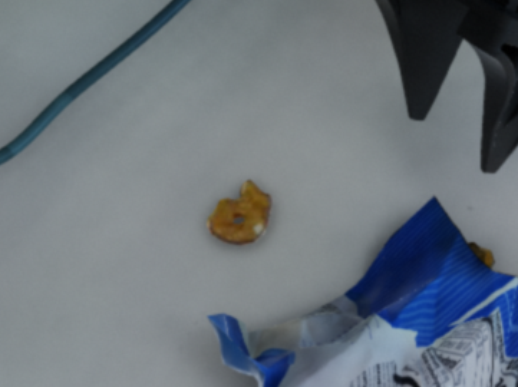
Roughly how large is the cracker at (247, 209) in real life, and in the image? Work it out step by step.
Physical size ≈ 4.1 cm
Edges: (222, 242), (262, 191)
Size in the image = √((262 − 222)² + (242 − 191)²) = 65 px
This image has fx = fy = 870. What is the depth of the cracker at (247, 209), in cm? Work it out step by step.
Depth = focal length × physical size ÷ size in the image = 870 × 4.1 ÷ 65 = 54.9 cm
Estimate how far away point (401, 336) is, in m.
0.443
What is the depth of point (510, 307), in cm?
45.4
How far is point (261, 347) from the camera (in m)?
0.473
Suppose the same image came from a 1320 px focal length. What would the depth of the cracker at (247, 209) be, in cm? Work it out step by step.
Depth = focal length × physical size ÷ size in the image = 1320 × 4.1 ÷ 65 = 83.3 cm
